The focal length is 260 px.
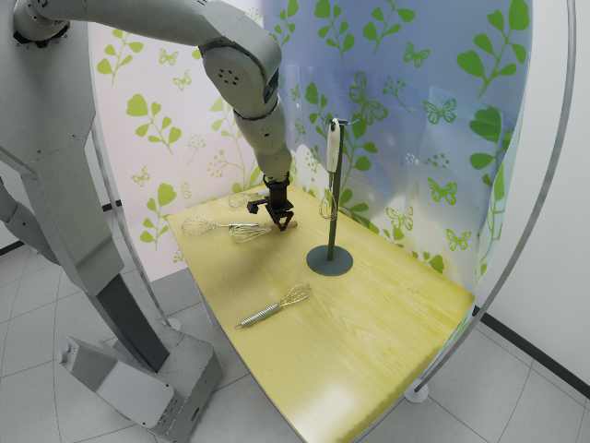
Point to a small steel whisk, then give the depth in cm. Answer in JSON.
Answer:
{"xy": [275, 305], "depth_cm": 59.0}

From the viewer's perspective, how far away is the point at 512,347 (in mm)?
1069

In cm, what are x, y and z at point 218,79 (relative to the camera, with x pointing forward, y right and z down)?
(35.6, -12.2, -22.7)

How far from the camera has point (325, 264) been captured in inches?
29.25

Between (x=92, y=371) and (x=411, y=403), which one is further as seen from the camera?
(x=411, y=403)

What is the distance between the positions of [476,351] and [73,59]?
2115 mm

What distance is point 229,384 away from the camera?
1064 mm

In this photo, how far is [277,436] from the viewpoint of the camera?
2.781ft

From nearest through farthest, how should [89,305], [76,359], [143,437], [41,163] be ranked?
[41,163] → [76,359] → [143,437] → [89,305]

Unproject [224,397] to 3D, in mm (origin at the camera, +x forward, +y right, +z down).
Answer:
(1001, -339, 845)

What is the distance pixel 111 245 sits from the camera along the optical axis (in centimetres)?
61.9

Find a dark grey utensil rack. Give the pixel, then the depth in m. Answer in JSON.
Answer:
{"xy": [335, 255], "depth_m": 0.778}

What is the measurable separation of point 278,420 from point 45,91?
1410mm

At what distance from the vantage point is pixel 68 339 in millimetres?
524

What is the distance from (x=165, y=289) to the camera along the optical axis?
1.592 m

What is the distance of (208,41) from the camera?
28.7cm

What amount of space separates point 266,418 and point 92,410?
3.113 feet

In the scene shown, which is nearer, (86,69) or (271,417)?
(86,69)

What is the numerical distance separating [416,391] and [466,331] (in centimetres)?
53.6
